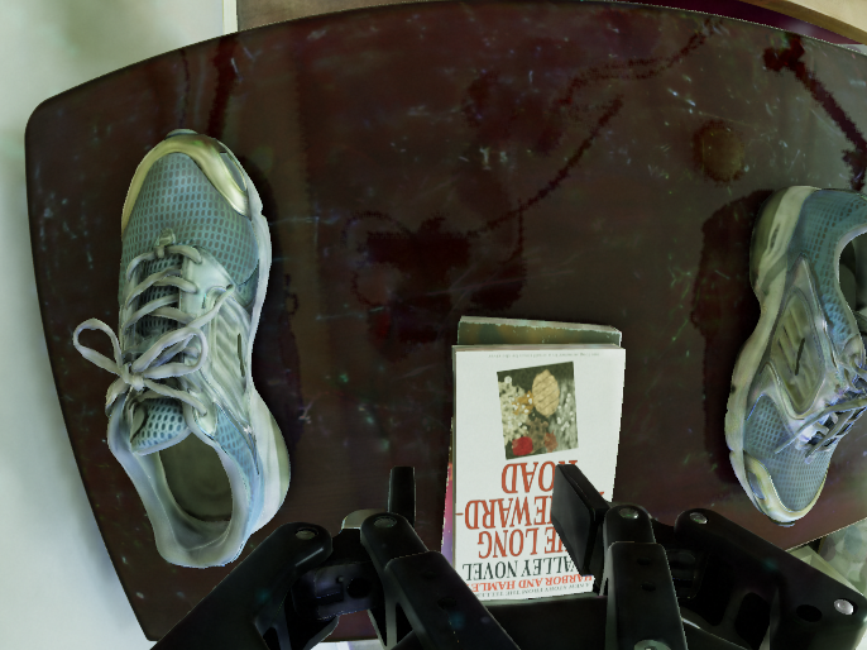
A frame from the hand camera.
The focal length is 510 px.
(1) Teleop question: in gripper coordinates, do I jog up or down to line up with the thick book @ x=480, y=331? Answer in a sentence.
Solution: In the tool frame, pointing straight at the thick book @ x=480, y=331 requires the gripper to move up.
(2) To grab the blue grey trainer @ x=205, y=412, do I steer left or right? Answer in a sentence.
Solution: Relative to the end effector, the blue grey trainer @ x=205, y=412 falls on the left.
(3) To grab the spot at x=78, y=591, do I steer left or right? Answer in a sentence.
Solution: Relative to the end effector, the spot at x=78, y=591 falls on the left.
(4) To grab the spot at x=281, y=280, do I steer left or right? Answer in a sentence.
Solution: Relative to the end effector, the spot at x=281, y=280 falls on the left.
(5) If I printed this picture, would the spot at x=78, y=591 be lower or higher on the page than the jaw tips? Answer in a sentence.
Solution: In the picture, the spot at x=78, y=591 appears lower than the jaw tips.
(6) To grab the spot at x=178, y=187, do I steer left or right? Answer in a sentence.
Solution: Relative to the end effector, the spot at x=178, y=187 falls on the left.
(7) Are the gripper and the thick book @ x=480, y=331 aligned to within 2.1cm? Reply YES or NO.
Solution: NO
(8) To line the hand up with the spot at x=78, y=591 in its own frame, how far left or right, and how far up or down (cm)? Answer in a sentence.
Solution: The sideways and vertical offset from the gripper's axis to the spot at x=78, y=591 is 32.4cm to the left and 18.4cm down.
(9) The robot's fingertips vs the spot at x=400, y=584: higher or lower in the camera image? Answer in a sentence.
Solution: The robot's fingertips are higher in the camera image.
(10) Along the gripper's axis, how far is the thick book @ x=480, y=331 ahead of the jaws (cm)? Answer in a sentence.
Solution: The gripper's remaining advance to be level with the thick book @ x=480, y=331 is 14.6cm.
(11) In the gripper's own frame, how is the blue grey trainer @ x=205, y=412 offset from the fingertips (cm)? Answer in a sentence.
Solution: In the end effector's own frame, reaching the blue grey trainer @ x=205, y=412 takes a move of 12.4cm to the left, 1.0cm up and 7.0cm forward.
